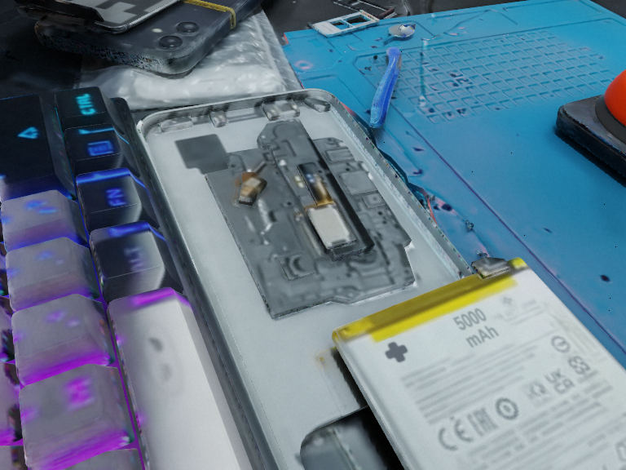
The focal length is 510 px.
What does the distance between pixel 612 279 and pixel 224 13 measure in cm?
20.4

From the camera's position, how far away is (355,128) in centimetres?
19.8

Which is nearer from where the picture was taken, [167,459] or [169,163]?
[167,459]

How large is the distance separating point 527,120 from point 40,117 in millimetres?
198

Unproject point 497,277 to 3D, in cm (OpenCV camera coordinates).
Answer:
(5.3, 1.2, 14.7)

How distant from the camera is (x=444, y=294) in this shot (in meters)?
0.141

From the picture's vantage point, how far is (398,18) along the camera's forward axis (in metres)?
0.303

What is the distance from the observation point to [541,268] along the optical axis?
0.169 m

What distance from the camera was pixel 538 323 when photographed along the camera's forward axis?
0.138 meters

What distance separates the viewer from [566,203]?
0.636 ft

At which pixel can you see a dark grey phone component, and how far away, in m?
(311,171), 0.176 m

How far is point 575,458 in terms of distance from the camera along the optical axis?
4.51 inches

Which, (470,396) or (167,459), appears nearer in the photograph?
(167,459)

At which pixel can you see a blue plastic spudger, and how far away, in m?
[393,73], 0.238 m

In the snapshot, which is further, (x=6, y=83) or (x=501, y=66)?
(x=501, y=66)

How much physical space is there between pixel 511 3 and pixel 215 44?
203 mm

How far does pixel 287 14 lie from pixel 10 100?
18.1 cm

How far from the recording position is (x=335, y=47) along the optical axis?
10.70 inches

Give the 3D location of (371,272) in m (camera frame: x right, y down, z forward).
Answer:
(0.017, 0.011, 0.153)
